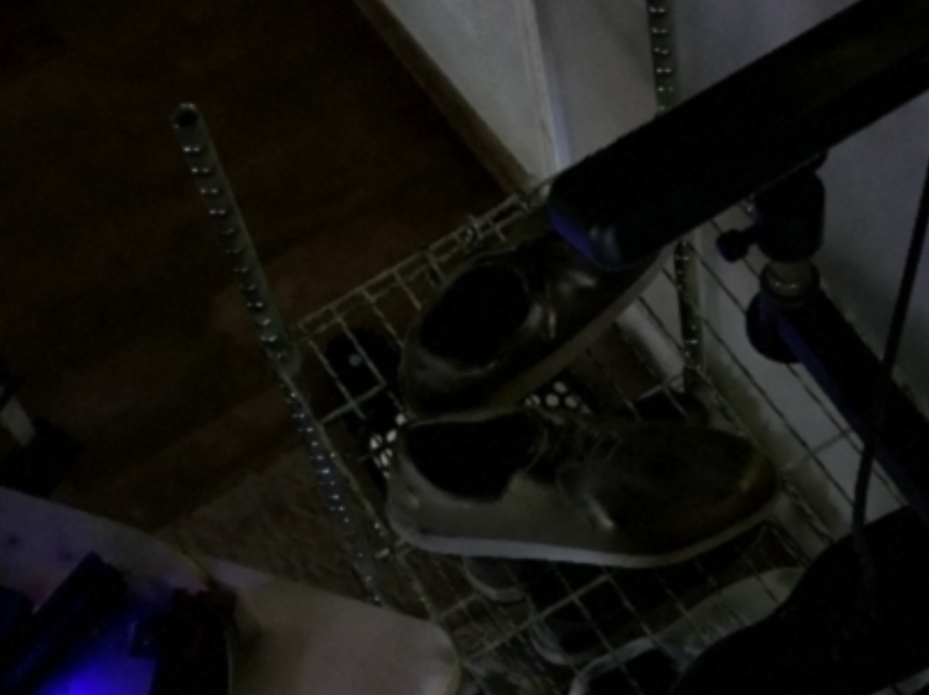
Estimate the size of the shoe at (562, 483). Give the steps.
True span ~ 28.4 cm
Edges: (389, 471), (778, 499)
Span in the image = sqrt((778 - 389)**2 + (499 - 471)**2) = 390 px
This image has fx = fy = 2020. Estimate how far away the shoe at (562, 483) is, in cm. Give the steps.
Depth = focal length * true span / span in the image = 2020 * 28.4 / 390 = 147.1 cm
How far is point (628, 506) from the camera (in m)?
1.45
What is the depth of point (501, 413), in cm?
148.8
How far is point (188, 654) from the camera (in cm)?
119.9
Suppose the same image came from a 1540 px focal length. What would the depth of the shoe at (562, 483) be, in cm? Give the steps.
Depth = focal length * true span / span in the image = 1540 * 28.4 / 390 = 112.1 cm
